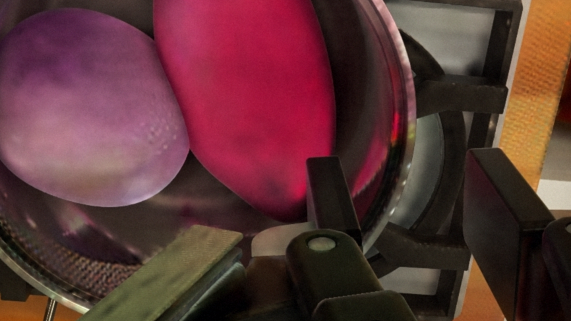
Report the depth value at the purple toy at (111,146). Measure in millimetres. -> 221 mm.
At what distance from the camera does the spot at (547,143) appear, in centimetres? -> 32.7 cm.
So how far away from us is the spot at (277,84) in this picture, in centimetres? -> 22.7 cm.
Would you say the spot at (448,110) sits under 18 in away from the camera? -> Yes.
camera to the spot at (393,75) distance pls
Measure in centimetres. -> 21.3 cm.
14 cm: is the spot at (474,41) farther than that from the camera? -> Yes.
